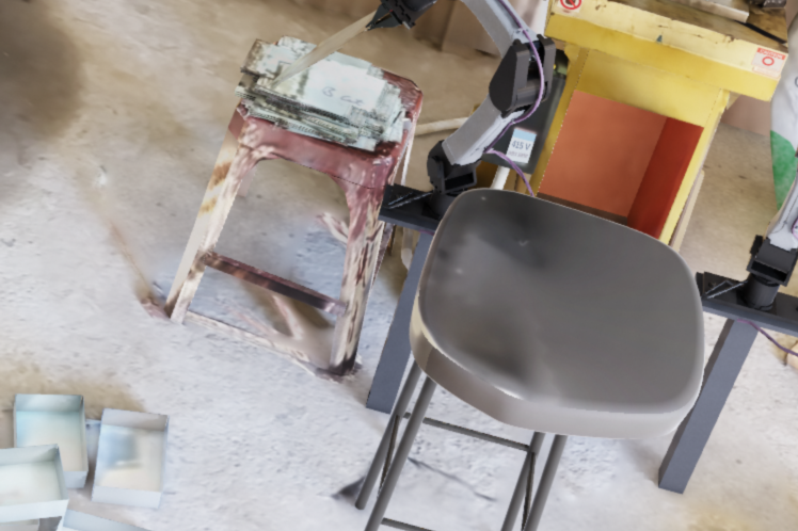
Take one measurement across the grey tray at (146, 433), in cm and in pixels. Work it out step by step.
True span ≈ 12.5 cm
Edges: (97, 454), (165, 462)
Apparent span = √((165 - 97)² + (462 - 454)²) = 68 px
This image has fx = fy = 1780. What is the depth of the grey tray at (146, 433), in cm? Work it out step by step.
Depth = focal length × true span / apparent span = 1780 × 12.5 / 68 = 327.2 cm
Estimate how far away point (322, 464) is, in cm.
342.7
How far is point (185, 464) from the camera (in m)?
3.331
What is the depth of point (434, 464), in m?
3.510
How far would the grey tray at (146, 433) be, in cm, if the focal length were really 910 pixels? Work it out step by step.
Depth = focal length × true span / apparent span = 910 × 12.5 / 68 = 167.3 cm
